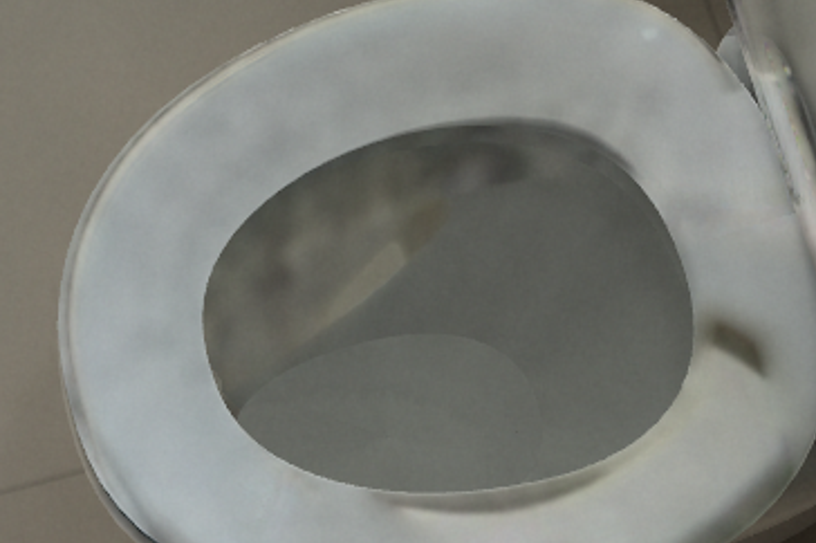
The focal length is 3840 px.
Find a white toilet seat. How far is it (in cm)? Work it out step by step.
Pixel: (261, 129)
Endpoints: (74, 416), (795, 209)
Apparent size = √((795 - 74)² + (416 - 209)²) = 750 px
Actual size ≈ 43.5 cm
Distance from the camera = focal length × actual size / apparent size = 3840 × 43.5 / 750 = 222.7 cm
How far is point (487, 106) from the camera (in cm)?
220.9
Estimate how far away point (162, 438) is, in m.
2.121
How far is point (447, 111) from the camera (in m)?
2.206
